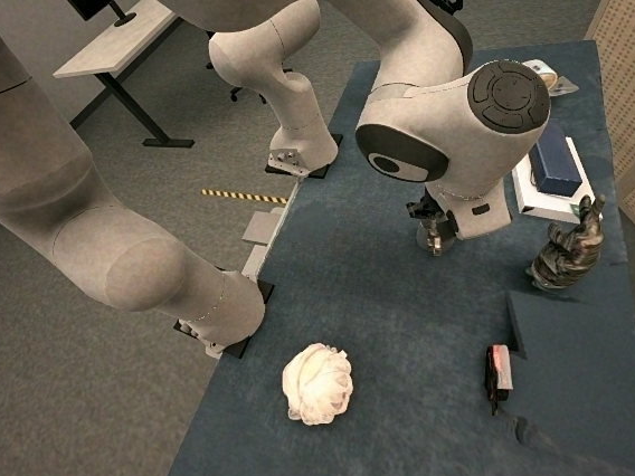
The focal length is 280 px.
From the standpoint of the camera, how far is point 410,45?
29.1cm

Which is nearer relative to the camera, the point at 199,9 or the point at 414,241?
the point at 199,9

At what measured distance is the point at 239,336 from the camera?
2.012ft

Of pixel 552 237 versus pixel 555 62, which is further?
pixel 555 62

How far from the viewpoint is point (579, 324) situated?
1.515ft

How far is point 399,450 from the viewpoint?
1.496 feet

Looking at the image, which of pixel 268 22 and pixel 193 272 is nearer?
pixel 193 272

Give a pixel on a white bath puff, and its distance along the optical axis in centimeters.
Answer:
(309, 389), 45.9 centimeters

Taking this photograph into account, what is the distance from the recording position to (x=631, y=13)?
89.0 centimetres

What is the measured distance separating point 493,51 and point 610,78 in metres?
0.58

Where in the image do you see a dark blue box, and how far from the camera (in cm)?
(557, 188), 54.7 cm

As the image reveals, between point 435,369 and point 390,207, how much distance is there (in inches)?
14.40

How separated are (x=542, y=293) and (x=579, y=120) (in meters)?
0.47

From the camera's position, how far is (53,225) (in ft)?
1.14

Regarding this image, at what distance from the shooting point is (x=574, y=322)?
1.527ft

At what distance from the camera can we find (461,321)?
1.703ft

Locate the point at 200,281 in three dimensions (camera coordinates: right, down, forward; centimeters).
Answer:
(-19.2, 7.1, 47.5)

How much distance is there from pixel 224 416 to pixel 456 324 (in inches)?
18.98

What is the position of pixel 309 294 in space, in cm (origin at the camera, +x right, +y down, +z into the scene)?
(-1.7, 12.7, 63.9)
